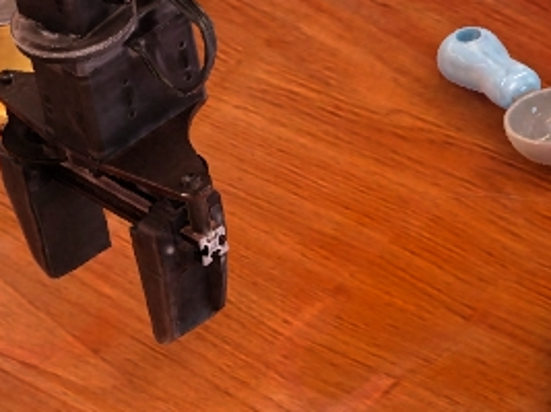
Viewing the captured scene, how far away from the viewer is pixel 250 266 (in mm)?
1809

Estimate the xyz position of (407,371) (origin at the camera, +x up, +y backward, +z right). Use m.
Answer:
(-0.054, -1.758, 0.043)

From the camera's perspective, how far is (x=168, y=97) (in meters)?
1.687

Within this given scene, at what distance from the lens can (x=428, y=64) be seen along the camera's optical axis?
1.899 metres

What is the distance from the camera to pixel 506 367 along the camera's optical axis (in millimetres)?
1756

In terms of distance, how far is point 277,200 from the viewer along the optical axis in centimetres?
183.9

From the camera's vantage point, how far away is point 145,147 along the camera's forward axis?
1681 mm

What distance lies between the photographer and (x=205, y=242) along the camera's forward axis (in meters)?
1.669

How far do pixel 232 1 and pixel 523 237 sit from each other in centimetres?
18.2

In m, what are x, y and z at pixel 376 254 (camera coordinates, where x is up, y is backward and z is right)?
(-0.016, -1.810, 0.034)

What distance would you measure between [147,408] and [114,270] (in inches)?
3.03

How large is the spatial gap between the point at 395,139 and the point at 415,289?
0.087 m

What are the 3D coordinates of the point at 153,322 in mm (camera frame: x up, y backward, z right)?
(-37, -1702, -39)

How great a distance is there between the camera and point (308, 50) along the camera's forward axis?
6.268 ft

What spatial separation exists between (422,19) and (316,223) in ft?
0.413

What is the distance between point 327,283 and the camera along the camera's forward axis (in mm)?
1799

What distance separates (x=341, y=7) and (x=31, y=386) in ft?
0.776

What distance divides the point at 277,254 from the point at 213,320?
0.041 meters
